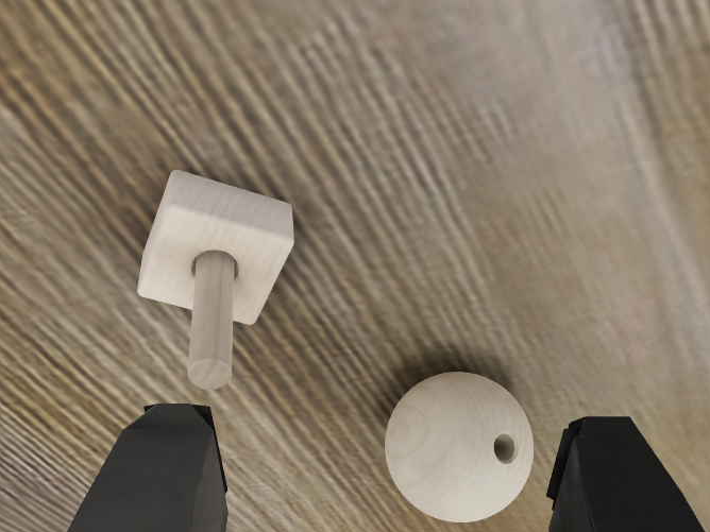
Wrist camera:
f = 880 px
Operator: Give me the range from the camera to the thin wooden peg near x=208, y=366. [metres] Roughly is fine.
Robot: Estimated at 0.18 metres.
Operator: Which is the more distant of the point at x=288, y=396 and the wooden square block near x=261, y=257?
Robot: The point at x=288, y=396 is farther.
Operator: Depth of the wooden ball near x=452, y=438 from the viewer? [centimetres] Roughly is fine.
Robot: I'd say 23 centimetres.
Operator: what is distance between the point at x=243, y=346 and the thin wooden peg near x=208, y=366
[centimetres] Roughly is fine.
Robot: Roughly 7 centimetres.
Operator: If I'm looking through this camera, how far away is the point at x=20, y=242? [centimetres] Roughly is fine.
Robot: Roughly 22 centimetres from the viewpoint.
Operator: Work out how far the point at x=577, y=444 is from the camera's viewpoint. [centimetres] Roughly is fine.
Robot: 12 centimetres or so.
